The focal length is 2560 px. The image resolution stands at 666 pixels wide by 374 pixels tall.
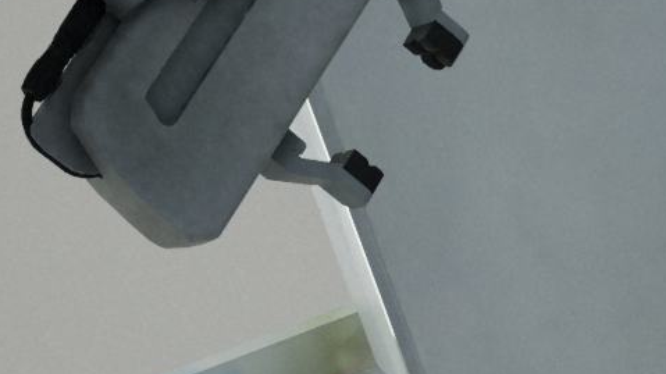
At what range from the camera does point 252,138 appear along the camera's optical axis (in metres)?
0.958

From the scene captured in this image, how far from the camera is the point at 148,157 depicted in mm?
938

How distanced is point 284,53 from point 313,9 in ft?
0.072

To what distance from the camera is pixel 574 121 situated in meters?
1.483

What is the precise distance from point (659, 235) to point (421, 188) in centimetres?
14.3

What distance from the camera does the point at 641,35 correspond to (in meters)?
1.483

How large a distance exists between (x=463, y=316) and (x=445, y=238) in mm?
47

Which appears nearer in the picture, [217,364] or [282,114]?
[282,114]

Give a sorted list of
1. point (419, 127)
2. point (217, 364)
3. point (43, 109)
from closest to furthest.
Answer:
point (43, 109)
point (419, 127)
point (217, 364)

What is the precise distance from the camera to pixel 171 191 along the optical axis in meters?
0.941

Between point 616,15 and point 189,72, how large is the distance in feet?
1.881

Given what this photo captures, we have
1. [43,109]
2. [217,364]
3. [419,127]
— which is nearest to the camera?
[43,109]

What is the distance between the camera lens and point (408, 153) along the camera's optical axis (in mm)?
1474

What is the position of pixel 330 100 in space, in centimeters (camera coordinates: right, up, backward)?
(-0.2, 4.9, -146.7)

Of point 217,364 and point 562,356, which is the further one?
point 217,364

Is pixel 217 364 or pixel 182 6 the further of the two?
pixel 217 364

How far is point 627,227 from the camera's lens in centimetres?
149.3

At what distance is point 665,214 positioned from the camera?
149.5 cm

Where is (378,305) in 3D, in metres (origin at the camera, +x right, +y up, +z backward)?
(0.027, -0.070, -1.527)

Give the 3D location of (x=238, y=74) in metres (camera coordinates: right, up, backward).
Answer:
(-0.035, 0.042, -0.958)

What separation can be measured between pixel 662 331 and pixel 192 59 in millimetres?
615

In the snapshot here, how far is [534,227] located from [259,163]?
0.548 meters

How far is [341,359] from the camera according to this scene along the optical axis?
5.502 feet
